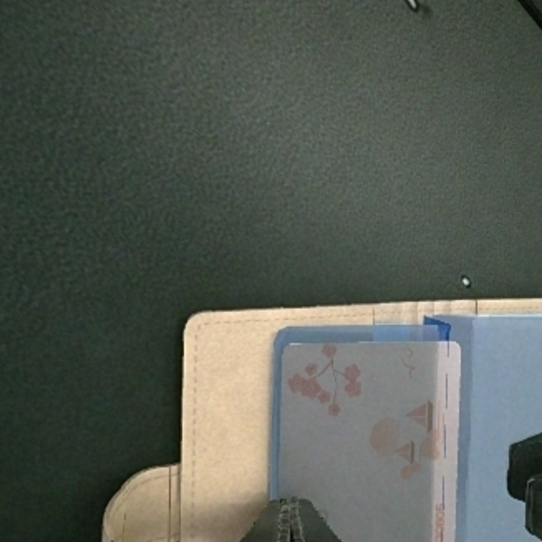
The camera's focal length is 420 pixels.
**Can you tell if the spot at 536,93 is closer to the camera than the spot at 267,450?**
No.

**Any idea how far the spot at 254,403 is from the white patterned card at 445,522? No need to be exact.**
They're about 7 cm apart.

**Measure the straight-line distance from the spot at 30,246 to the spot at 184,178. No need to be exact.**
Roughly 4 cm in a straight line.

